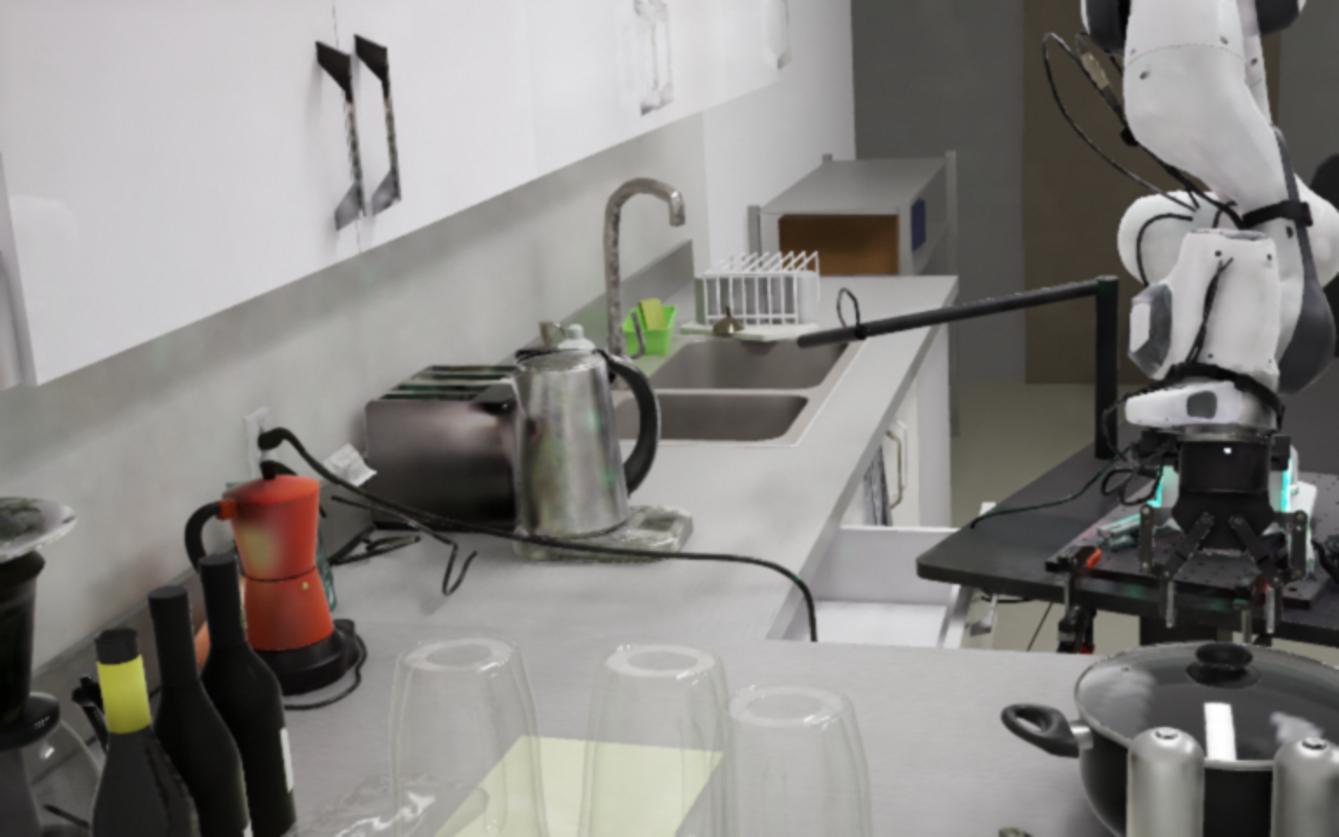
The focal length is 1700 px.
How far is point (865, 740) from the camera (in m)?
1.657
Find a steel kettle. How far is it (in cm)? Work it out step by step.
Location: (583, 428)
Opposite edges: (582, 352), (596, 536)
Span in pixels = sqrt((596 - 582)**2 + (536 - 352)**2) = 185 px
Actual span ~ 24.0 cm
Depth = focal length * actual span / span in pixels = 1700 * 24.0 / 185 = 220.5 cm
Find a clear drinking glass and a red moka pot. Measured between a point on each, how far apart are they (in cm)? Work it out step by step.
Clear drinking glass: pixel (459, 691), depth ~ 131.5 cm
Red moka pot: pixel (281, 543), depth ~ 181.6 cm
Offset in the image plane ~ 26.3 cm
Depth offset = 181.6 - 131.5 = 50.1 cm
Total distance = sqrt(offset in the image plane**2 + depth offset**2) = sqrt(26.3**2 + 50.1**2) = 56.6 cm
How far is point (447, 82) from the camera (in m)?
1.840
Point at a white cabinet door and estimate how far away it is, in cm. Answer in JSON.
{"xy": [595, 46], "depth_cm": 234.1}
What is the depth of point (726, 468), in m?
2.577
